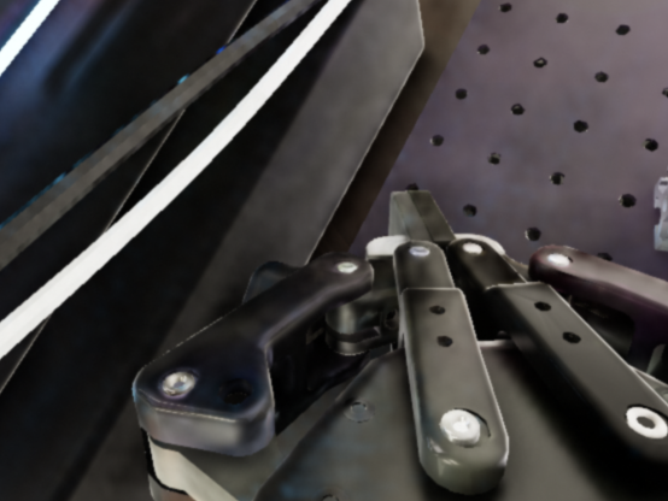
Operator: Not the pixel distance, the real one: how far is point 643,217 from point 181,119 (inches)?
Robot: ~6.8 inches
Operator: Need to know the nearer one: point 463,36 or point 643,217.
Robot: point 643,217
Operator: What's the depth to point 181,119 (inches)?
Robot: ~7.2 inches
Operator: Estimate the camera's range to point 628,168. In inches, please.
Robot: ~8.0 inches
